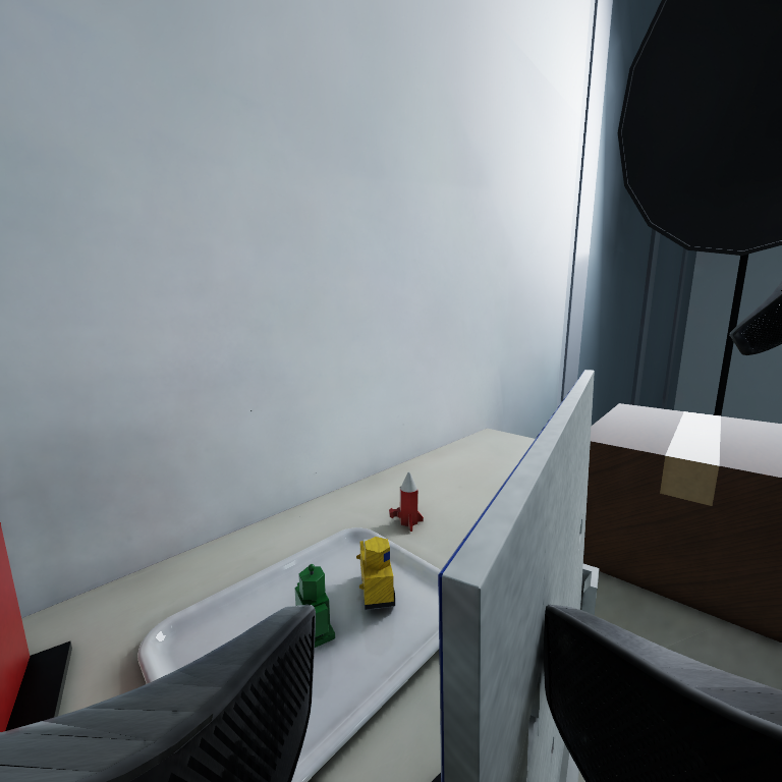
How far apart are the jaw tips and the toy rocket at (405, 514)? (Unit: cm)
~44.0 centimeters
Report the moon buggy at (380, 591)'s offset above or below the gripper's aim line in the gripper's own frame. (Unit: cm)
10.0 centimeters down
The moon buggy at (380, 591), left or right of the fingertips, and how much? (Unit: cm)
1.9 centimeters to the left
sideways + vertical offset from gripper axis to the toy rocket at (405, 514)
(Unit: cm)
1.2 centimeters to the right / 6.3 centimeters down
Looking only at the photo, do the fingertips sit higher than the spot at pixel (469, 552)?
no
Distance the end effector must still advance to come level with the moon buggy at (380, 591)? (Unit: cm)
~28.0 centimeters
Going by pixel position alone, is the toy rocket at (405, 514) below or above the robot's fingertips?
above
